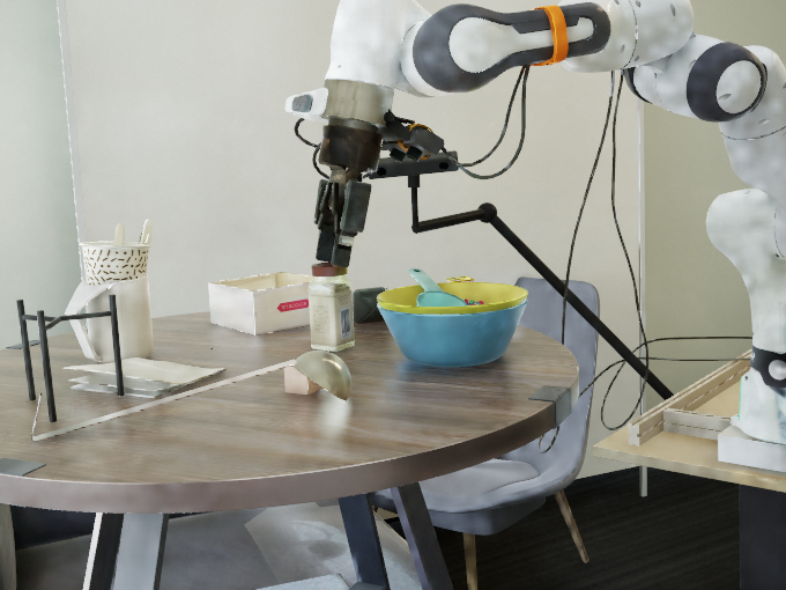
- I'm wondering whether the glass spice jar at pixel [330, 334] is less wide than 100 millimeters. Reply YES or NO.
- YES
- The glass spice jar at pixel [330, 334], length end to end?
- Around 93 millimeters
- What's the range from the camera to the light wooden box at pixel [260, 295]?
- Around 1276 millimeters
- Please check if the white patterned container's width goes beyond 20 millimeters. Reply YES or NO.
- YES
